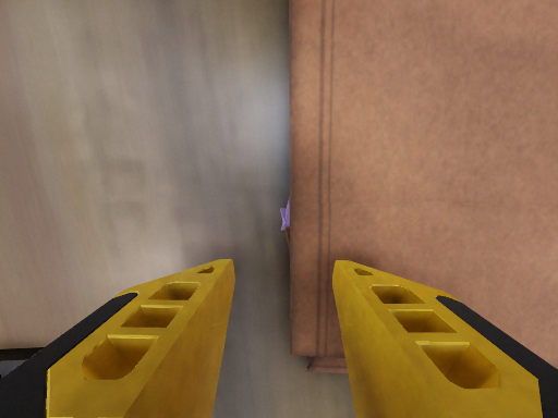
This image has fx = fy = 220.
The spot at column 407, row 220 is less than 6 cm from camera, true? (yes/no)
No
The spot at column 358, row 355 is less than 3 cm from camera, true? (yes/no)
No
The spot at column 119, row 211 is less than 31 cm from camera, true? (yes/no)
Yes
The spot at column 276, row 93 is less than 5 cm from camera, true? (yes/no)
No
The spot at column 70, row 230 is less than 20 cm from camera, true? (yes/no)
Yes
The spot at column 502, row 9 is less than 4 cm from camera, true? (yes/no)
No
